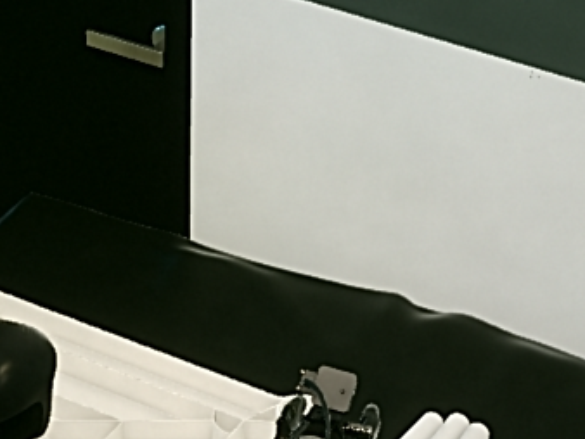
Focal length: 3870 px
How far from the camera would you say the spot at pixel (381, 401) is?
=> 4.61 m
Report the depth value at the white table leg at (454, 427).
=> 4.53 m
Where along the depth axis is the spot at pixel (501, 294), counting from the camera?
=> 4.79 m
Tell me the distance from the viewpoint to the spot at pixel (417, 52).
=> 4.64 m
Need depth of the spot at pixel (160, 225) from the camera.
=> 5.20 m
